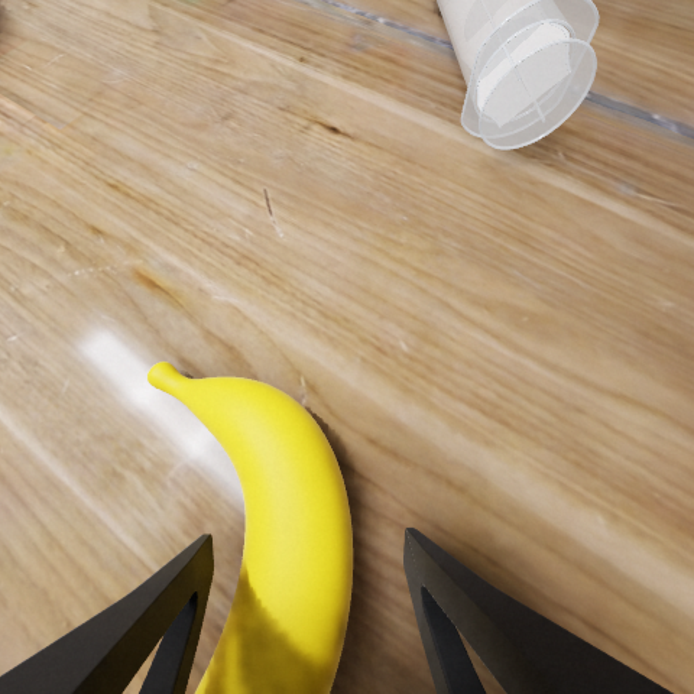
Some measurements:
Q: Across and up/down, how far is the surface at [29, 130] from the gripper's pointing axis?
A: Left 18.5 cm and up 18.7 cm.
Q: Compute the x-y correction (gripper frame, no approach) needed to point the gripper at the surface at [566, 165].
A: Right 16.0 cm and up 15.8 cm.
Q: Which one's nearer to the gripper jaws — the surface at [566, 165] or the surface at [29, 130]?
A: The surface at [566, 165].
